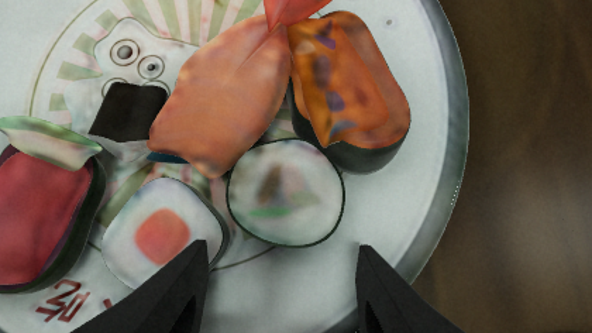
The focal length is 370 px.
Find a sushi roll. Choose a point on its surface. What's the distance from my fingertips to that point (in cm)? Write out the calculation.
Where the fingertips would meet: at (282, 258), depth ≈ 10.8 cm
Sushi roll: at (281, 179), depth ≈ 11.8 cm
Ahead = object depth - fingertip depth = 11.8 - 10.8 = 1.0 cm
Right of the fingertips ≈ -0.1 cm
Down from the fingertips ≈ -2.2 cm
Total distance = √(ahead² + right² + down²) = √(1.0² + (-0.1)² + (-2.2)²) = 2.4 cm
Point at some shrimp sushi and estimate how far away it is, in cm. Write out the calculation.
Pixel: (234, 92)
Opposite edges: (208, 42), (283, 101)
Span in the image = √((283 - 208)² + (101 - 42)²) = 95 px
Real span ≈ 3.0 cm
Distance from the camera = focal length × real span / span in the image = 370 × 3.0 / 95 = 11.7 cm
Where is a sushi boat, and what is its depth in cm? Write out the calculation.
Pixel: (348, 103)
Opposite edges: (303, 20), (378, 170)
Span in the image = √((378 - 303)² + (170 - 20)²) = 168 px
Real span ≈ 5.2 cm
Distance from the camera = focal length × real span / span in the image = 370 × 5.2 / 168 = 11.5 cm
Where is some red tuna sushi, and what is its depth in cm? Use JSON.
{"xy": [37, 189], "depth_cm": 10.8}
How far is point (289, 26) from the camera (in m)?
0.114
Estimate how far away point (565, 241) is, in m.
0.138
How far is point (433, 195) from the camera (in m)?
0.119
